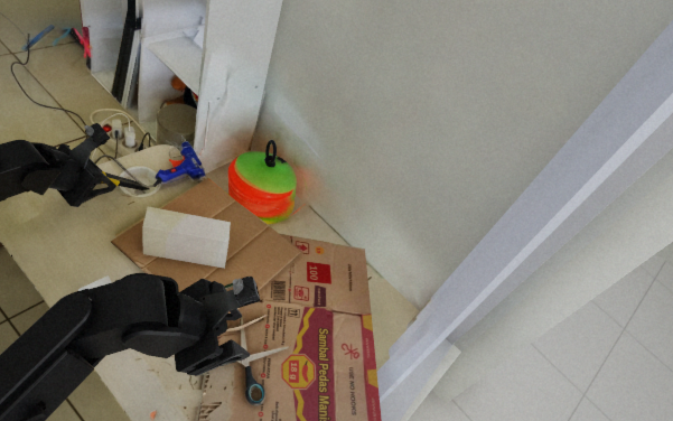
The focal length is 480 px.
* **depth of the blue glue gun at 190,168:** 1.02m
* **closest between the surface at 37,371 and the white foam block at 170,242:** The surface at 37,371
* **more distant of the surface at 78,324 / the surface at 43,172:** The surface at 43,172
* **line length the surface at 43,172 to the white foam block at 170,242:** 0.23m
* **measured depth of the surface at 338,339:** 0.89m
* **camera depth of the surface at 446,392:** 1.36m
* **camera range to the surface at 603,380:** 1.60m
